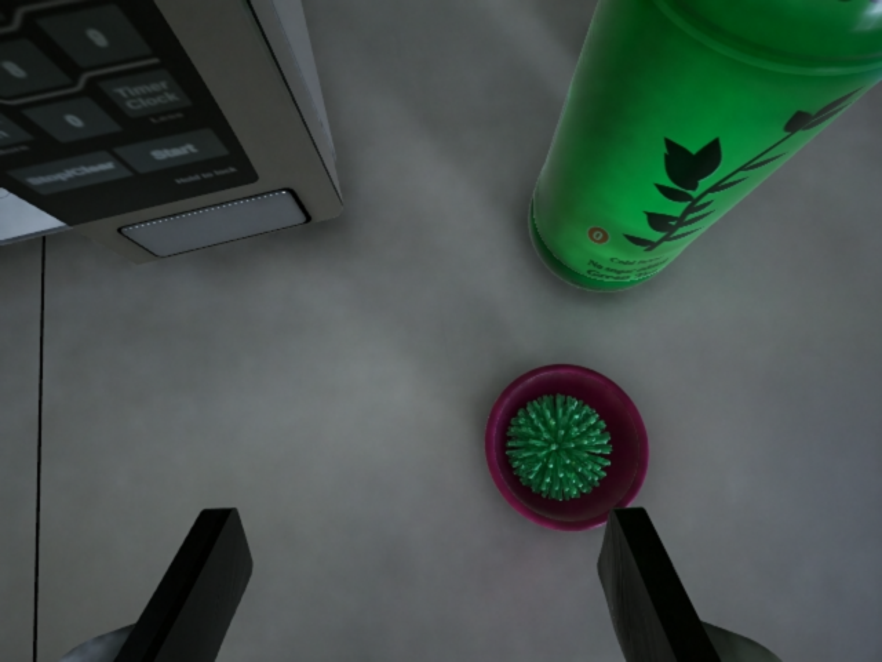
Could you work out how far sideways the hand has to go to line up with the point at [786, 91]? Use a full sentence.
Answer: The horizontal offset in the image from the tool tip to the point at [786, 91] is 0.070 meters to the right.
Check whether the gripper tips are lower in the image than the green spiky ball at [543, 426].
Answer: Yes.
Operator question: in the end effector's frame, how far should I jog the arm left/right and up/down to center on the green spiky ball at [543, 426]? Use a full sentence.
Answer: Aligning the claw with the green spiky ball at [543, 426] in the gripper's own frame takes 0.042 meters to the right and 0.022 meters down.
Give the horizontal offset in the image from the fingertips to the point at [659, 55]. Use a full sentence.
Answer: For the fingers to line up with the point at [659, 55], the hand should shift 0.049 meters to the right.
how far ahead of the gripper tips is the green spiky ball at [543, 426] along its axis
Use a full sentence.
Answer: In the pointing direction, the distance still to close between the jaws and the green spiky ball at [543, 426] is 0.053 meters.
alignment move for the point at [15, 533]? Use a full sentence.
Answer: To point right at the point at [15, 533], I need to shift 0.178 meters to the left and 0.082 meters down.
